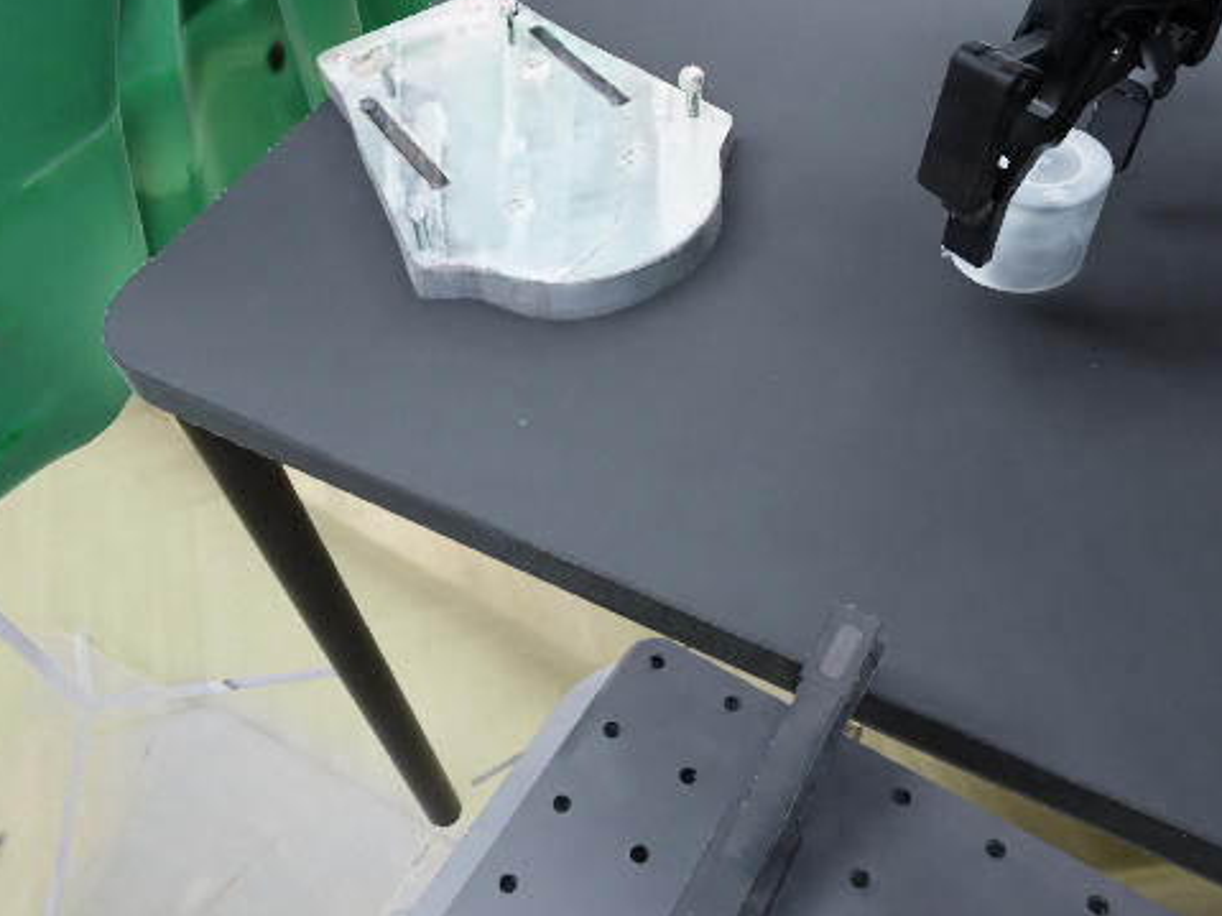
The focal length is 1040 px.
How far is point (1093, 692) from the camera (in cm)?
36.0
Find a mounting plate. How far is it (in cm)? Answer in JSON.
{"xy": [611, 195], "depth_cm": 51.7}
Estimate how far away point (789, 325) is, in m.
0.48
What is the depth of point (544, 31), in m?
0.62
